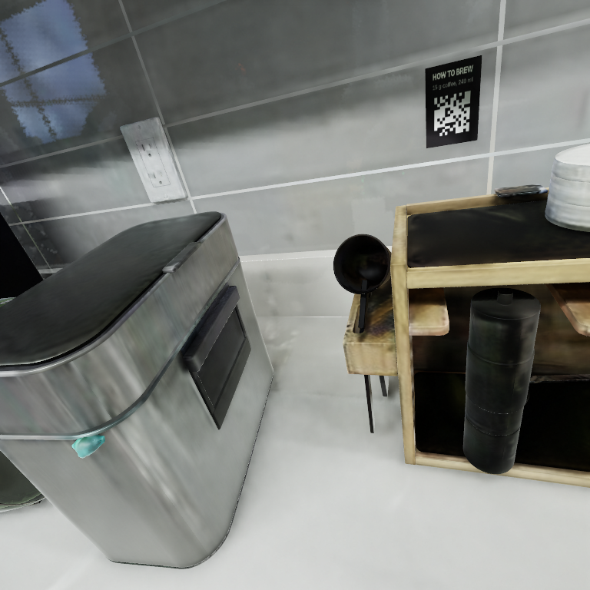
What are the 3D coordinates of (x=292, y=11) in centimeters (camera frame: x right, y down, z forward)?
(-0.3, -29.9, 35.7)

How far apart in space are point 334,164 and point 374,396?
11.18 inches

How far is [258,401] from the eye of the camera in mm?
375

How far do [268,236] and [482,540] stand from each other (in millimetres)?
414

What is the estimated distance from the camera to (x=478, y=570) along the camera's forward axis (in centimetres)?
23.0

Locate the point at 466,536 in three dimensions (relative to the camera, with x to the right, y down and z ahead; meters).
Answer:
(0.126, 0.177, 0.248)

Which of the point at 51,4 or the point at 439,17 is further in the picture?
the point at 51,4

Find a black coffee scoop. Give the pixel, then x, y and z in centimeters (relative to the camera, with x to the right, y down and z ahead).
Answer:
[367,263], at (6.0, -2.6, 28.1)

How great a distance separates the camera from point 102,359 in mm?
176

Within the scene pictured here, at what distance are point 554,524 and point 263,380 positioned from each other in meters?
0.28

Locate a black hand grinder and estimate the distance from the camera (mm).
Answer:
(501, 348), 209 mm

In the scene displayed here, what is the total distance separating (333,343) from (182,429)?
0.27 meters

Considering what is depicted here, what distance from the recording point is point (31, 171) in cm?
58.1

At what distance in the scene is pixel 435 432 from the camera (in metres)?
0.31

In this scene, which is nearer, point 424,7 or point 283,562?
point 283,562

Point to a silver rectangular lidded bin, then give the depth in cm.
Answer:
(162,429), 21.4 cm

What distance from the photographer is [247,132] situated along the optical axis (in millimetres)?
437

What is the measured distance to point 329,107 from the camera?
1.292ft

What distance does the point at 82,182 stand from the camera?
0.56 metres

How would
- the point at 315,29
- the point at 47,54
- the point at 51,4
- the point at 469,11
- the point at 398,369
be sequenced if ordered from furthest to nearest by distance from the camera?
1. the point at 47,54
2. the point at 51,4
3. the point at 315,29
4. the point at 469,11
5. the point at 398,369
